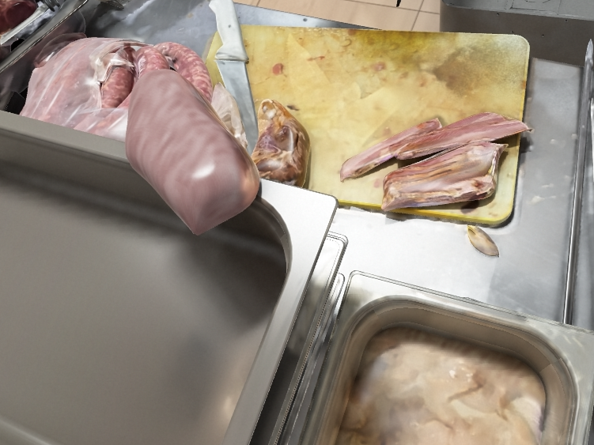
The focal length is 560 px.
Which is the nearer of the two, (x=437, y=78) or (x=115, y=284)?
(x=115, y=284)

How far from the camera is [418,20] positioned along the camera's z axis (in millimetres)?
1844

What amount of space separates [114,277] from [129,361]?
0.302 feet

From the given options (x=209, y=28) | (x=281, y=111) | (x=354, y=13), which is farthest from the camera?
(x=354, y=13)

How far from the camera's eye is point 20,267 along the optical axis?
24.10 inches

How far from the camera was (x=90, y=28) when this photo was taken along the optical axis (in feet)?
3.33

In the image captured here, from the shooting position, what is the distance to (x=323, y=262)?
1.779ft

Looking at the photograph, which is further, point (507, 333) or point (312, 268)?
point (507, 333)

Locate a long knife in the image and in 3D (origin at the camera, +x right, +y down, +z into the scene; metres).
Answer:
[232,72], at (-0.099, -0.233, 0.867)

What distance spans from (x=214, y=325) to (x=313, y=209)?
0.545 ft

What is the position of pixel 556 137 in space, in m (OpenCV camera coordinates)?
(0.346, -0.114, 0.743)

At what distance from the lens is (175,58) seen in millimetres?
892

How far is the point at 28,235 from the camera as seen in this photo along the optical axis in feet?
2.05

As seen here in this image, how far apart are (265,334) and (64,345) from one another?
257mm

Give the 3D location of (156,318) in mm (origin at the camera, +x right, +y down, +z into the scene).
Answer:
(-140, 96, 554)

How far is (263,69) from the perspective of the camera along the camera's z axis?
0.87 meters

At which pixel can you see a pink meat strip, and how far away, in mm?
(474, 131), 734 mm

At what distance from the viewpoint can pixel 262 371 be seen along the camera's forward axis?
414 mm

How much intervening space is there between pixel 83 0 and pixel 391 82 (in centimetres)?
52.3
